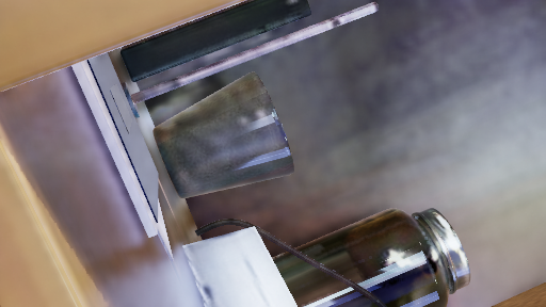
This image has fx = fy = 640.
Say which is nearer to the lens: the thin white stick at (x=270, y=47) or the drinking glass at (x=207, y=133). -> The thin white stick
Say which is nearer to the lens: pixel (x=274, y=280) or pixel (x=62, y=104). -> Pixel (x=62, y=104)
Say which is nearer to the lens: pixel (x=366, y=232) or pixel (x=105, y=20). -> Pixel (x=105, y=20)
Say which is nearer to the lens: pixel (x=531, y=242) or pixel (x=65, y=33). -> Pixel (x=65, y=33)
what is distance between the drinking glass at (x=207, y=133) and pixel (x=366, y=232)
Measure in inches. -> 5.4 in
How far from the thin white stick at (x=270, y=47) is pixel (x=62, y=104)? Measure in inches. -> 7.9 in
